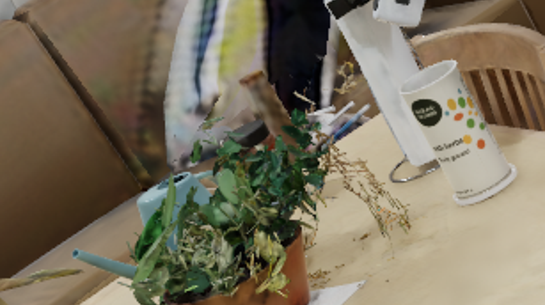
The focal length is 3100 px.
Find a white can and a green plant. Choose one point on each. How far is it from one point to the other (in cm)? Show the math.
White can: at (434, 110), depth ≈ 418.3 cm
Green plant: at (252, 236), depth ≈ 407.6 cm
Offset in the image plane ≈ 28.8 cm
Depth offset = 418.3 - 407.6 = 10.7 cm
Distance = √(offset in the image plane² + depth offset²) = √(28.8² + 10.7²) = 30.7 cm
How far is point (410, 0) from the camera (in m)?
4.23
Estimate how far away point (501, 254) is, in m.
3.98
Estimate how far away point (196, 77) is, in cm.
634.8
